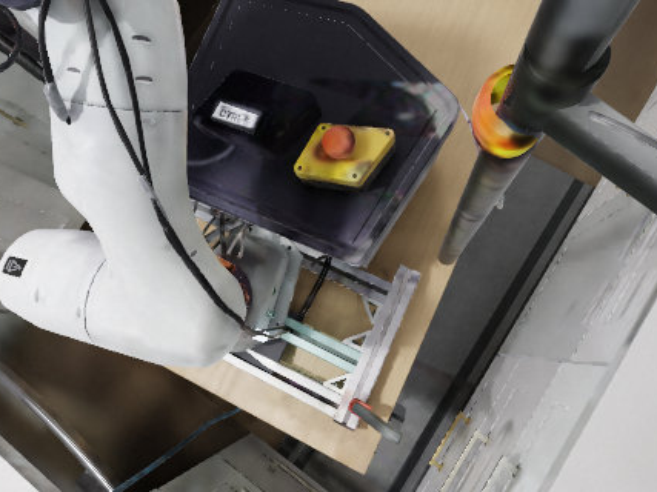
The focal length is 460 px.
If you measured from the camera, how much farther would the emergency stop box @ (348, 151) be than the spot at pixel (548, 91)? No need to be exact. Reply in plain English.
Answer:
The emergency stop box @ (348, 151) is 36 cm farther back.
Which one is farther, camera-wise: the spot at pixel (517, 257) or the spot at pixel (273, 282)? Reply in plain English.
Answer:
The spot at pixel (517, 257), I'd say.
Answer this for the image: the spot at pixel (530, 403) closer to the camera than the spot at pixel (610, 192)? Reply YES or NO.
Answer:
YES
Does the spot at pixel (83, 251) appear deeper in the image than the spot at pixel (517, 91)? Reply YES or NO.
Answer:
YES
